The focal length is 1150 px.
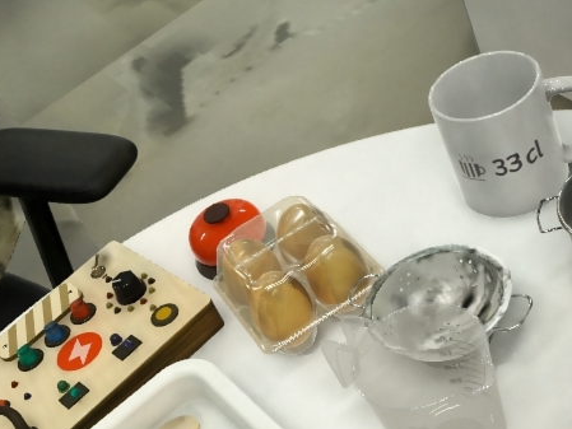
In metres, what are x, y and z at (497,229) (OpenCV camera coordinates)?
(0.156, 0.011, 0.856)

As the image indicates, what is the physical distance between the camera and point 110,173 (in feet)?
3.988

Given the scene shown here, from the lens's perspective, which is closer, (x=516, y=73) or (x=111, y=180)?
(x=516, y=73)

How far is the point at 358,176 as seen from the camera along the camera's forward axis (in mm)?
966

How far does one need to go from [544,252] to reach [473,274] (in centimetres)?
6.0

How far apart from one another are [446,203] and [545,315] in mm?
152

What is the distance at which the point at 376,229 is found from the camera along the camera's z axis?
906mm

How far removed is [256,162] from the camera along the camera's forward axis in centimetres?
235.7

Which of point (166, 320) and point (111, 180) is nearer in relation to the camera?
point (166, 320)

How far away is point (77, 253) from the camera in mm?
2019

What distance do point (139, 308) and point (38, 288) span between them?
63.7cm

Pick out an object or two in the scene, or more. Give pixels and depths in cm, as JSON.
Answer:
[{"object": "clear plastic cup", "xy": [450, 376], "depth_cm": 73.6}, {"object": "steel small bowl", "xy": [474, 299], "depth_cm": 79.6}, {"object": "clear egg pack", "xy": [271, 267], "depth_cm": 80.5}, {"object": "white mug", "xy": [477, 136], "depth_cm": 81.5}]

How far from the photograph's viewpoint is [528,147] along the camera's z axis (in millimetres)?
823

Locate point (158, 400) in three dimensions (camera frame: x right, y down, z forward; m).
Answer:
(-0.091, 0.133, 0.816)

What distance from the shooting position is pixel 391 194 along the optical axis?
932 millimetres

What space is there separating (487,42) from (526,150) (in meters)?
1.484

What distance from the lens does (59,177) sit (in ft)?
4.056

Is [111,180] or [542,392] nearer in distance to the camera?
[542,392]
